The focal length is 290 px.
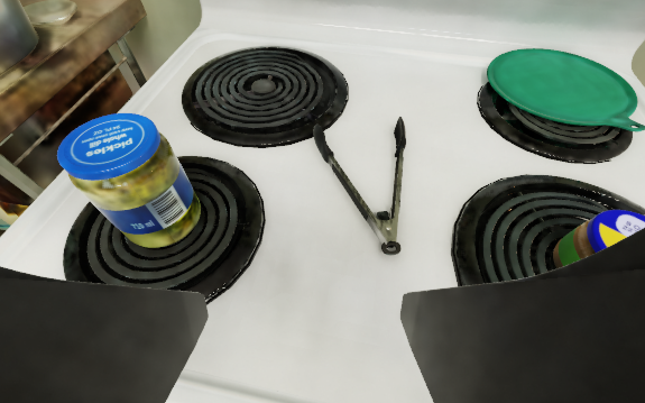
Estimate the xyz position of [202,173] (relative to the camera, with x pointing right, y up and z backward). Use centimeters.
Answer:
(-13.9, 3.2, -32.9)

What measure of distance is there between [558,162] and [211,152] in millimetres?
434

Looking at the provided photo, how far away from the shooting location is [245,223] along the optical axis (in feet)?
0.956

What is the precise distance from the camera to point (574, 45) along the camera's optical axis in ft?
1.603

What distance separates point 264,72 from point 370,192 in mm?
267

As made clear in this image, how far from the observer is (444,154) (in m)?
0.373

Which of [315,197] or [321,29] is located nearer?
[315,197]

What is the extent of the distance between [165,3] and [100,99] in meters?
0.260

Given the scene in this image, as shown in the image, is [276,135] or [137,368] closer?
[137,368]

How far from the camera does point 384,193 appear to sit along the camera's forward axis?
33.4 centimetres

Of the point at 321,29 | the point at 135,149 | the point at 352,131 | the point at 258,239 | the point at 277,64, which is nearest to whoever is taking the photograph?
the point at 135,149

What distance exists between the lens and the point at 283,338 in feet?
0.782

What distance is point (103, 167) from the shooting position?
0.620 ft

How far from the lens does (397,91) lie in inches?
17.64

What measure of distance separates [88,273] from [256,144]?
0.221 meters

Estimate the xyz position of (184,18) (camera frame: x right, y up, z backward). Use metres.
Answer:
(-0.323, 0.424, -0.673)

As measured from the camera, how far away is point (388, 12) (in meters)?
0.500
